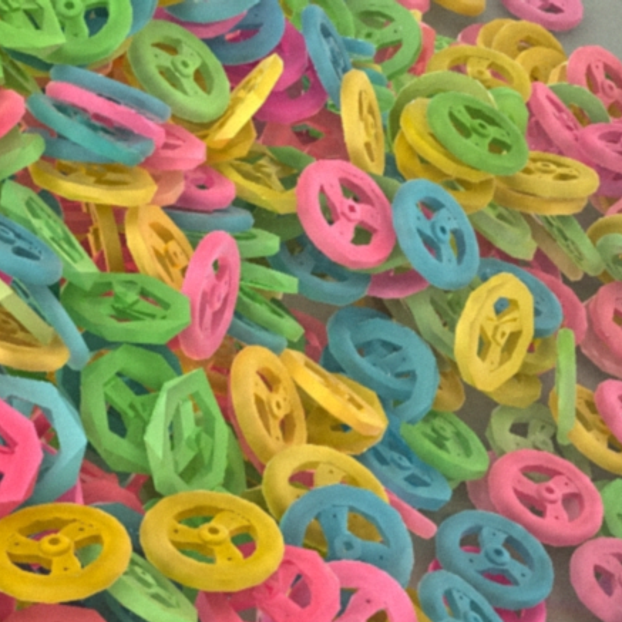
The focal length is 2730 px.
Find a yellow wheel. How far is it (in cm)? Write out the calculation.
Pixel: (228, 575)
Endpoints: (139, 536), (283, 545)
Size in the image = sqrt((283 - 139)^2 + (545 - 536)^2) = 144 px
Real size: about 3.0 cm
Depth = focal length * real size / size in the image = 2730 * 3.0 / 144 = 56.9 cm
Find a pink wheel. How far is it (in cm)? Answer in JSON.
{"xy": [582, 581], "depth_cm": 66.3}
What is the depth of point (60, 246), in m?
0.608
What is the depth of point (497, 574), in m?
0.659
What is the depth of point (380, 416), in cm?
66.7
